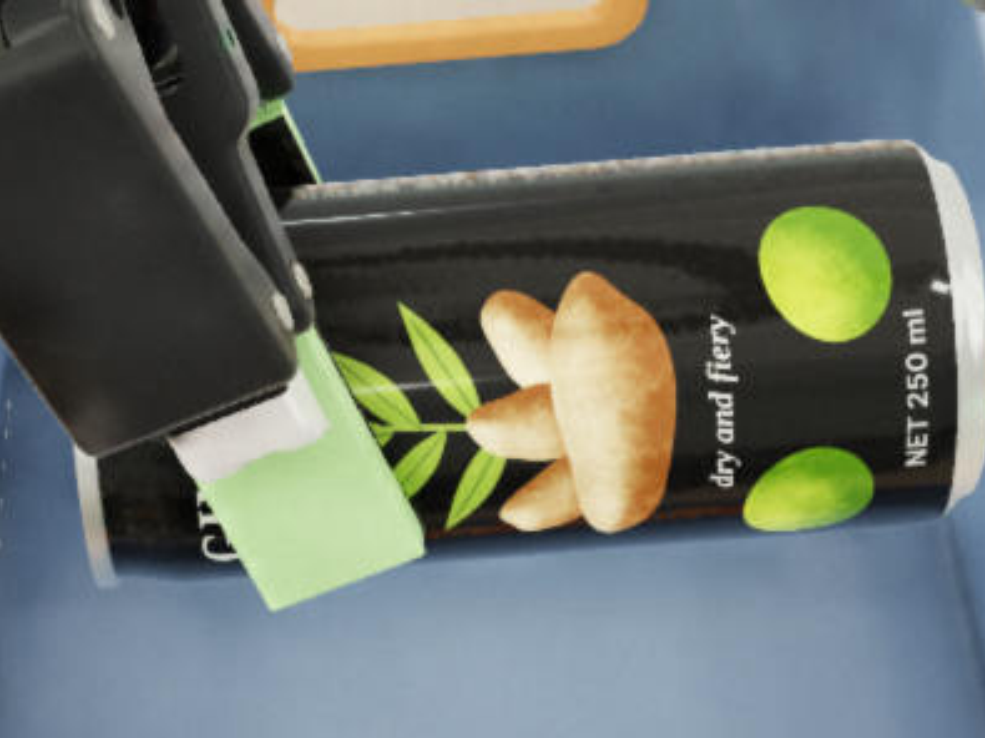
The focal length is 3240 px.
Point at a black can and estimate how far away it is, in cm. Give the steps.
Pixel: (801, 417)
Edge pixels: (620, 159), (651, 545)
Apparent span = √((651 − 620)² + (545 − 159)²) = 387 px
Real span ≈ 5.1 cm
Distance = focal length × real span / apparent span = 3240 × 5.1 / 387 = 42.7 cm
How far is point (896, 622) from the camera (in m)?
0.606
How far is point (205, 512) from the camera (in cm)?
41.6
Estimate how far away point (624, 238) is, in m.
0.415
